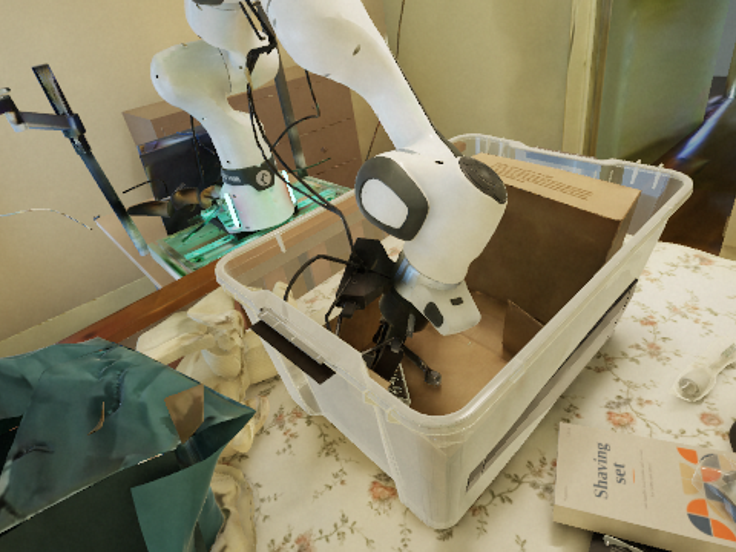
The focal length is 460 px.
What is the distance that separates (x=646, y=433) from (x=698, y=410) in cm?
8.3

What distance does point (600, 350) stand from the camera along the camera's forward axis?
72.9cm

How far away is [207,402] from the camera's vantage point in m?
0.422

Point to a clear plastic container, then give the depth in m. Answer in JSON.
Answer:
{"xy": [368, 416], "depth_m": 0.518}

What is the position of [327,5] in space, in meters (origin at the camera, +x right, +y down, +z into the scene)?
(-0.046, -0.306, 0.521)

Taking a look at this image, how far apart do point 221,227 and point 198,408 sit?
76.2 centimetres

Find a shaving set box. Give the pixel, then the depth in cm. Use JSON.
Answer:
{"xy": [617, 491], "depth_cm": 48.9}

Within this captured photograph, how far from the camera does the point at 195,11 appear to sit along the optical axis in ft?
2.476

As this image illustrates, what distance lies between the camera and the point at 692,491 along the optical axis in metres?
0.475

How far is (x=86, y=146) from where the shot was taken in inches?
39.87

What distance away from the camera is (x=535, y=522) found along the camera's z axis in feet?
1.717

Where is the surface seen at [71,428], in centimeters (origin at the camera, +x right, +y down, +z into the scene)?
(-27.1, 13.9, 42.5)

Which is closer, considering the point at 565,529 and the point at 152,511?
the point at 152,511

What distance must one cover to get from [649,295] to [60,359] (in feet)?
2.870

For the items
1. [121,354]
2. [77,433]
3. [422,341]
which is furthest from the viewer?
[422,341]

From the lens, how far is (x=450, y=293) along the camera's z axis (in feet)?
1.878

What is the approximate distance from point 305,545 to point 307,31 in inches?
23.42

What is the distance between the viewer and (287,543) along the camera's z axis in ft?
1.781

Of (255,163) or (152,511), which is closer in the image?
(152,511)
